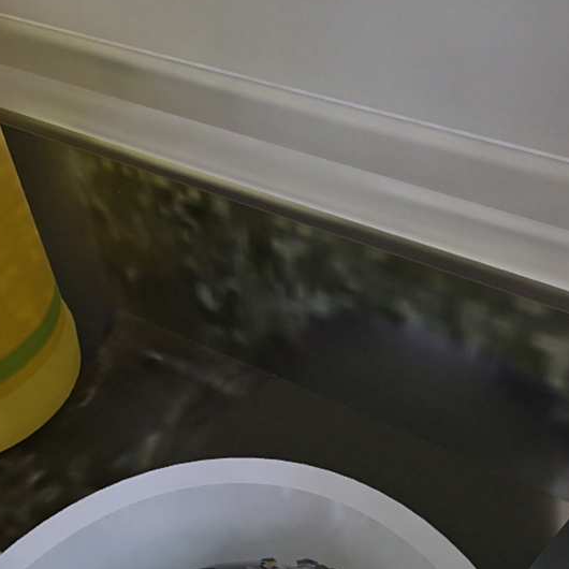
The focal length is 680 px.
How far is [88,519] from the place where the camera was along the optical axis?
0.117 m

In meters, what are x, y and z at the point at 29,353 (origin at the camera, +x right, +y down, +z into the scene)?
(-0.061, 0.017, 0.166)

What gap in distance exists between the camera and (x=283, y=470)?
123 mm

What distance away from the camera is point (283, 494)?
122mm

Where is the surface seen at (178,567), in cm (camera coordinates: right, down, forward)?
(-2.0, 5.3, 12.9)

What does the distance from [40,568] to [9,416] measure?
6.2 centimetres

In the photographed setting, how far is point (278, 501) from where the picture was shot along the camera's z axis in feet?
0.405

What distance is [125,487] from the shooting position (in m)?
0.121

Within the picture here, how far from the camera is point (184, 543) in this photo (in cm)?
12.7

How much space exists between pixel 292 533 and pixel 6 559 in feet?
0.160

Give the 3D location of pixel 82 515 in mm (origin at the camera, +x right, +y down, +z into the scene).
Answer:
(-35, 40, 118)

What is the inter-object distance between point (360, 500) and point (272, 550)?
0.023m

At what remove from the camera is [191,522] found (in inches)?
4.96

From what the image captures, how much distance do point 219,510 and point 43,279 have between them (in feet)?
0.250

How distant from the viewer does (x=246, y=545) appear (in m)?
0.129

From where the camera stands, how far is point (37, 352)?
168 millimetres

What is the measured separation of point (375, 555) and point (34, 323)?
9.6 centimetres

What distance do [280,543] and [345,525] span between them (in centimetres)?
1.5
